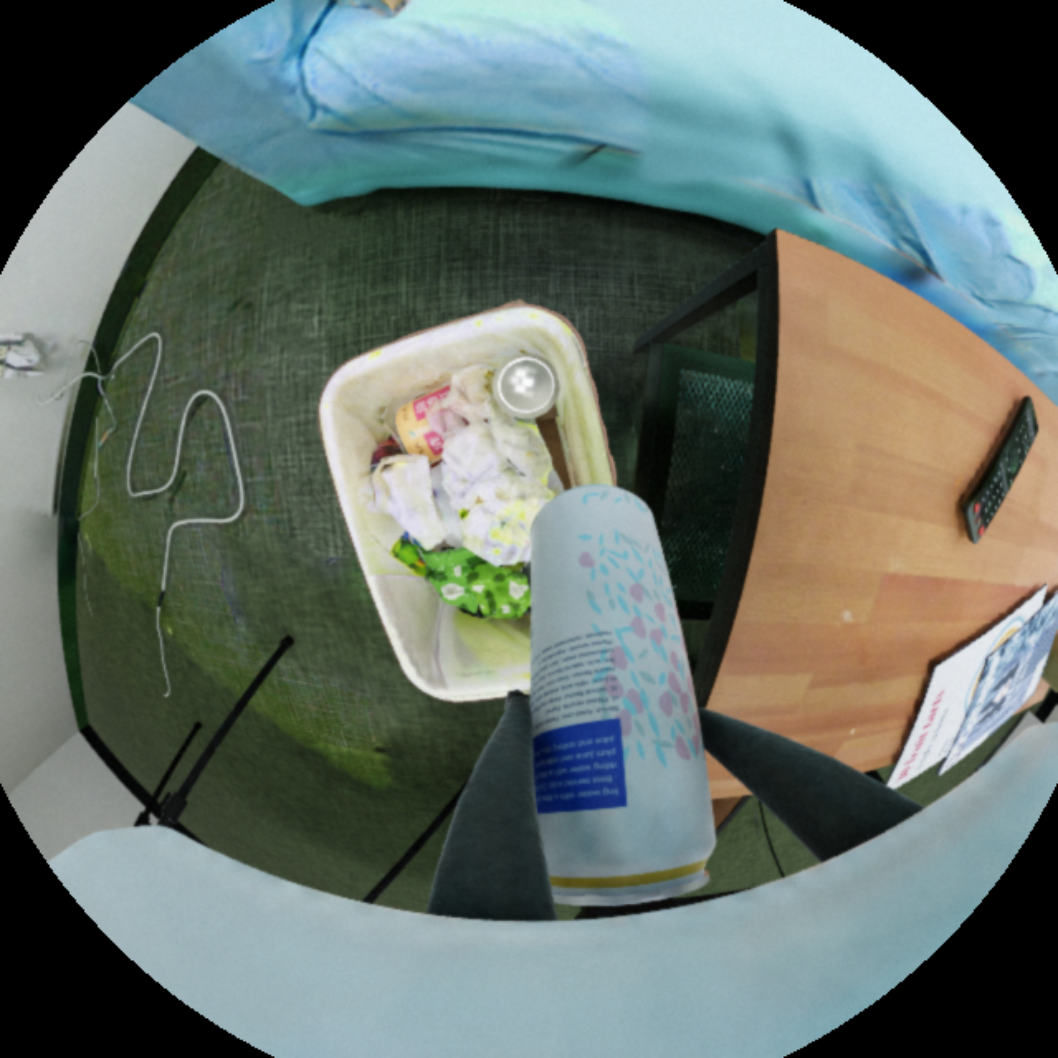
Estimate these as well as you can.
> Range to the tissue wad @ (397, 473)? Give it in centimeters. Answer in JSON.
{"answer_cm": 34.2}
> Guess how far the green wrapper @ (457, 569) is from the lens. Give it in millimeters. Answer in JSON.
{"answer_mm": 419}
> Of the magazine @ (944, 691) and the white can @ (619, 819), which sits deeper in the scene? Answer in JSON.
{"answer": "magazine"}
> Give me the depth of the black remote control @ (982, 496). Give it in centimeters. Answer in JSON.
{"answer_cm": 17.9}
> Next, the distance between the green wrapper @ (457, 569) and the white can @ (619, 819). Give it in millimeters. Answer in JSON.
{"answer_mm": 354}
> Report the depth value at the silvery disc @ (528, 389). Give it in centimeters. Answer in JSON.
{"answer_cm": 34.2}
